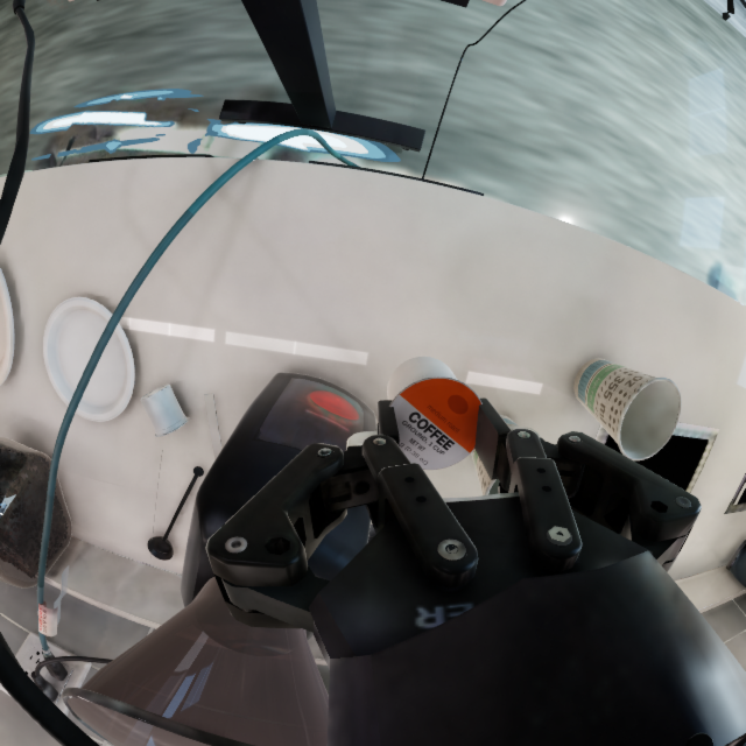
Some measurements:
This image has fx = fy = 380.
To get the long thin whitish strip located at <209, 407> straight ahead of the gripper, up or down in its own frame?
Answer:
down
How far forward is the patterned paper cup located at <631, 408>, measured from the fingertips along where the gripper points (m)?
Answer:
0.168 m
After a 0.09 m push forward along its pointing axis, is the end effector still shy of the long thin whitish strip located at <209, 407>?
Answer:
yes
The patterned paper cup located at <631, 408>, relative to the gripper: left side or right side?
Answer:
right
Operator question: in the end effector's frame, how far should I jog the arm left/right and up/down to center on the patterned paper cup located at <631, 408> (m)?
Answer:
0.274 m right and 0.079 m down
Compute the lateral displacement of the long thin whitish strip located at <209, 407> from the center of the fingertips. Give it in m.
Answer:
0.206 m left
